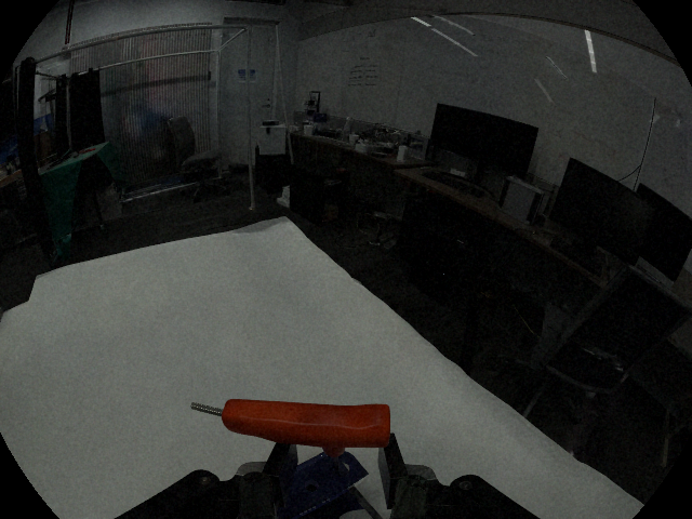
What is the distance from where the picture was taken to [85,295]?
0.970ft

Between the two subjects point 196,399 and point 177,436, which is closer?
point 177,436

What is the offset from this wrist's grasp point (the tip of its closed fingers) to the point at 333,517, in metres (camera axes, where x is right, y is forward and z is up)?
(-0.006, 0.030, -0.113)

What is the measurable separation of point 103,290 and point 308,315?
1.185 feet

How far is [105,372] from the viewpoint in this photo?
0.209 m

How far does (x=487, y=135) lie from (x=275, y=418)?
6.345ft

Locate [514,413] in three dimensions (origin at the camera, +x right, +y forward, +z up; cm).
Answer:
(17.2, 20.2, -15.7)

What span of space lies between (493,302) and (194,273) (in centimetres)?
186.2

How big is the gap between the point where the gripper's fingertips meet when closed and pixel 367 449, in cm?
12.1

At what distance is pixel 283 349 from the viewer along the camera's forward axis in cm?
29.3

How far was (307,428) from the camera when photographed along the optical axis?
8.9cm

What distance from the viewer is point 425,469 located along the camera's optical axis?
8.3 cm

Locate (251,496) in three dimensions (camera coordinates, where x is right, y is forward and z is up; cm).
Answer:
(-3.2, 6.1, -8.0)

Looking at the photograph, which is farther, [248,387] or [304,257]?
[304,257]

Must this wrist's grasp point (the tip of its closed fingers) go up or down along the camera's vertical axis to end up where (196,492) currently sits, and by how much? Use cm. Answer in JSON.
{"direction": "up", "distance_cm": 1.8}

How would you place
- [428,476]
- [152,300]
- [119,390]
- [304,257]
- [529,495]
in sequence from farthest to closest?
[304,257]
[152,300]
[119,390]
[529,495]
[428,476]

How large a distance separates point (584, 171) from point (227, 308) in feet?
5.083

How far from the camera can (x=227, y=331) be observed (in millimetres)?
303

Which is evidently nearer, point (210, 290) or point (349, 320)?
point (349, 320)

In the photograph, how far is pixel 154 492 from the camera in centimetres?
12.6

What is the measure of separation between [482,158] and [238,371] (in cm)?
187.9

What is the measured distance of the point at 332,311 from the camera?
1.129ft

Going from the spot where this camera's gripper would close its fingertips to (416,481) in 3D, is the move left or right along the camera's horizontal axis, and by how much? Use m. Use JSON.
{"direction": "right", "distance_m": 0.030}

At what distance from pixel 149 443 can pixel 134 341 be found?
0.145m

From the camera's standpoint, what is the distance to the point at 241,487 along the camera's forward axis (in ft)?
0.213

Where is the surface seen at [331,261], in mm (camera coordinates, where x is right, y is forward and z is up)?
(-24, 435, -3)

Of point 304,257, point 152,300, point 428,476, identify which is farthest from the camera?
point 304,257
